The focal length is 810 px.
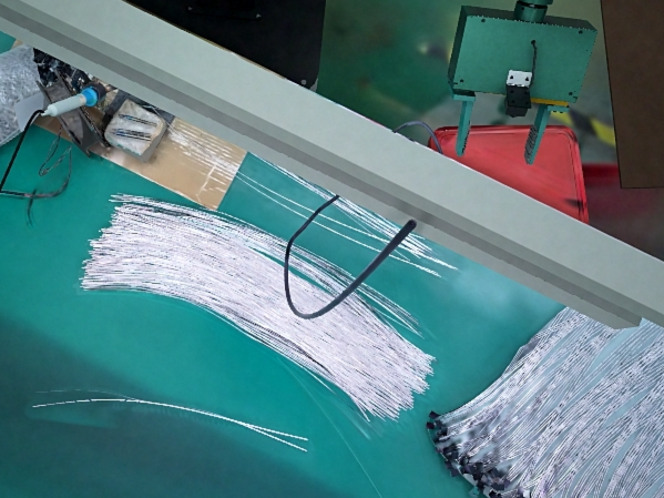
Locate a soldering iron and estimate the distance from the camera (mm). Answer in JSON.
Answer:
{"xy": [95, 89], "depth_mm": 1221}

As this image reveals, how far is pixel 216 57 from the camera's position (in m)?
0.542

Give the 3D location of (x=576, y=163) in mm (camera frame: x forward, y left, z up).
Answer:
(1793, -537, 188)

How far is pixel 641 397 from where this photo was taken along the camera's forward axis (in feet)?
4.543

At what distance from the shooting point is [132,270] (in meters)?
1.385

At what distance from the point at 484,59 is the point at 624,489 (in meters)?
0.807

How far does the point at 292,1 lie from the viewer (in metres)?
1.894

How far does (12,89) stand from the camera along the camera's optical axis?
135.1 centimetres

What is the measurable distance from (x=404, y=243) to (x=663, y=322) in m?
0.873

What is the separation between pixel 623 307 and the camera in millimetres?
562

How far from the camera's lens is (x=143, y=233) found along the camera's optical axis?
4.521 ft

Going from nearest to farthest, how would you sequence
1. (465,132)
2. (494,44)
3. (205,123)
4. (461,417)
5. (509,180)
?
(205,123) < (494,44) < (465,132) < (461,417) < (509,180)

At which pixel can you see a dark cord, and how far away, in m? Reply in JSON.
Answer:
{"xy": [322, 312], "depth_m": 0.886}

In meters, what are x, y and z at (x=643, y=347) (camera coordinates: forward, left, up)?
(1.405, -0.530, -0.168)

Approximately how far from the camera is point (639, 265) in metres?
0.539

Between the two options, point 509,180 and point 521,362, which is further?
point 509,180

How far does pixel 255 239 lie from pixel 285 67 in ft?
2.037

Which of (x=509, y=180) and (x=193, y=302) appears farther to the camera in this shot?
(x=509, y=180)

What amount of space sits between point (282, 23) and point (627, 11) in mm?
1090
